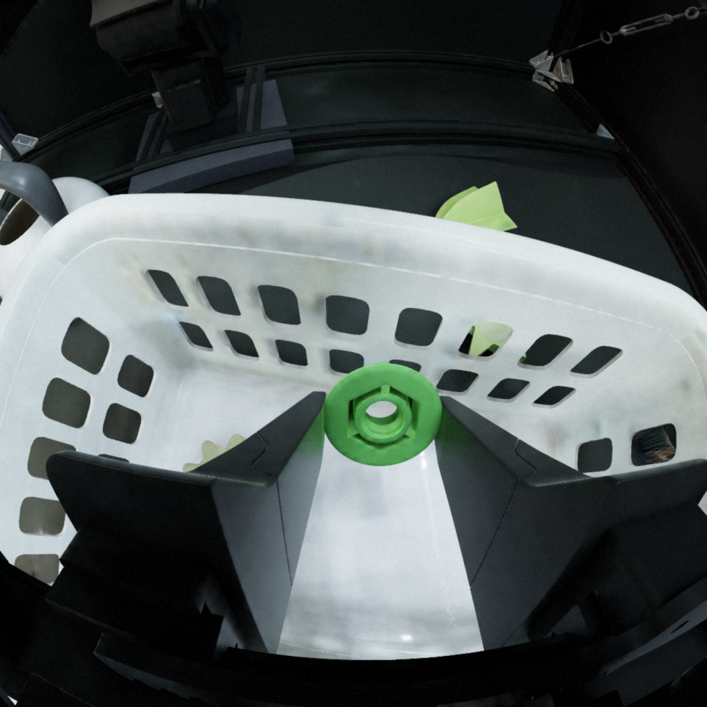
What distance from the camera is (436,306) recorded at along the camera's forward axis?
4.33 inches

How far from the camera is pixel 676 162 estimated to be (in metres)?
0.214

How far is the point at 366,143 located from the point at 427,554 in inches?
11.62

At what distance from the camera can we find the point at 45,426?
101mm

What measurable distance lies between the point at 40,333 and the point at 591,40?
57.2 centimetres

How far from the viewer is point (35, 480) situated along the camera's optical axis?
0.307 feet

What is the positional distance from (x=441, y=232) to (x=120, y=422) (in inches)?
8.01

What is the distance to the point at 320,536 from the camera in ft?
0.520

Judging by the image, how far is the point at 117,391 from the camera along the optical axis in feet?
0.465

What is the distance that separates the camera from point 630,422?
122 mm

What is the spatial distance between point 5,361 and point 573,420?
9.81 inches

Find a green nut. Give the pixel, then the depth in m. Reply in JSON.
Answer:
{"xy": [375, 446], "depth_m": 0.106}

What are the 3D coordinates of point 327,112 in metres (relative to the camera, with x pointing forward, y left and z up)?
(0.288, 0.025, 0.231)

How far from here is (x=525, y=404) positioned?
0.536 ft

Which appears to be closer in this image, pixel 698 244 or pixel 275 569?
pixel 275 569

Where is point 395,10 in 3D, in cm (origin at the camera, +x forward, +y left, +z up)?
(26.7, -4.7, 38.5)

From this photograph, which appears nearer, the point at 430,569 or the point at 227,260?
the point at 227,260

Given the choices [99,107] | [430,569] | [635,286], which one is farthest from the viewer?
[99,107]
